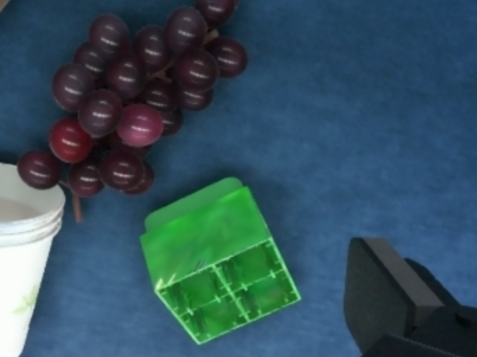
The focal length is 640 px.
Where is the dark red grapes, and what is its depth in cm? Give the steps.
Position in the image: (181, 85)
Edges: (83, 42), (183, 122)
Size in the image = √((183 − 83)² + (122 − 42)²) = 128 px
Physical size ≈ 6.4 cm
Depth = focal length × physical size / size in the image = 640 × 6.4 / 128 = 32.0 cm
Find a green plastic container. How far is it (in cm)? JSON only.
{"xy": [234, 246], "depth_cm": 31.0}
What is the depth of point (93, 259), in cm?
37.1
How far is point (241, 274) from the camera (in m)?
0.336
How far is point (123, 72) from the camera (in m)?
0.310
